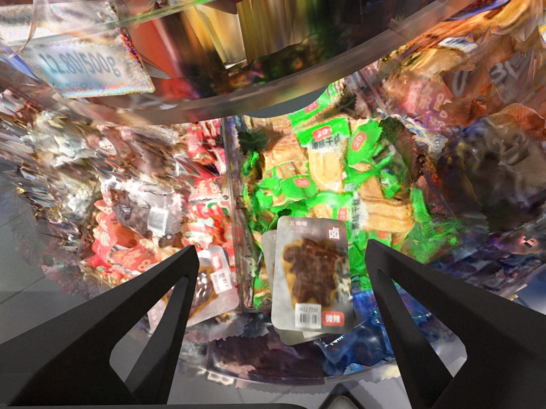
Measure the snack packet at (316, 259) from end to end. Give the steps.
True span ≈ 11.1 cm
Opposite edges: (311, 331), (319, 217)
Span in the image = √((319 - 311)² + (331 - 217)²) = 114 px
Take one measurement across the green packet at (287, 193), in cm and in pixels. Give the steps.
True span ≈ 6.2 cm
Opposite edges: (272, 199), (316, 182)
Span in the image = √((316 - 272)² + (199 - 182)²) = 47 px
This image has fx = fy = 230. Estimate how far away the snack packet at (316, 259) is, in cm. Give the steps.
Depth = focal length × true span / span in the image = 230 × 11.1 / 114 = 22.4 cm
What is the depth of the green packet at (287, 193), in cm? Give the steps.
Depth = focal length × true span / span in the image = 230 × 6.2 / 47 = 30.3 cm
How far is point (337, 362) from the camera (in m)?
0.418
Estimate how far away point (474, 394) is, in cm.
5.6
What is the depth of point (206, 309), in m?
0.265
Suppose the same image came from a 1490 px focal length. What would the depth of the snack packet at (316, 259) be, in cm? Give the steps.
Depth = focal length × true span / span in the image = 1490 × 11.1 / 114 = 145.1 cm
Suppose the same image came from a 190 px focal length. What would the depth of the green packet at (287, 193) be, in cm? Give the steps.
Depth = focal length × true span / span in the image = 190 × 6.2 / 47 = 25.1 cm
